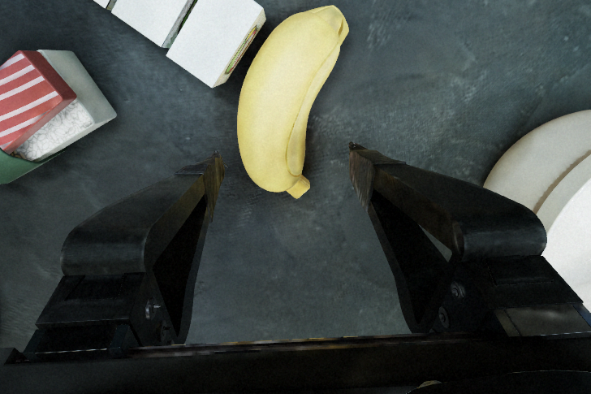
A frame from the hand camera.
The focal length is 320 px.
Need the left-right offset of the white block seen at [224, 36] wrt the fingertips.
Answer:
Roughly 0.9 in to the left.
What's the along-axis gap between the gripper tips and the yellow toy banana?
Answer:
About 0.2 in along the axis.
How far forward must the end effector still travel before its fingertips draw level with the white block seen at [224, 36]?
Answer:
Close to 0.4 in.
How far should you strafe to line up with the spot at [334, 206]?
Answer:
My estimate is 1.1 in to the right.
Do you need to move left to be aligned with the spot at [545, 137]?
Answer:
no
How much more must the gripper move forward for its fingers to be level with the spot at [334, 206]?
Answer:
Estimated 0.6 in.
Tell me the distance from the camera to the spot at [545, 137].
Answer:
Its depth is about 5.8 in.
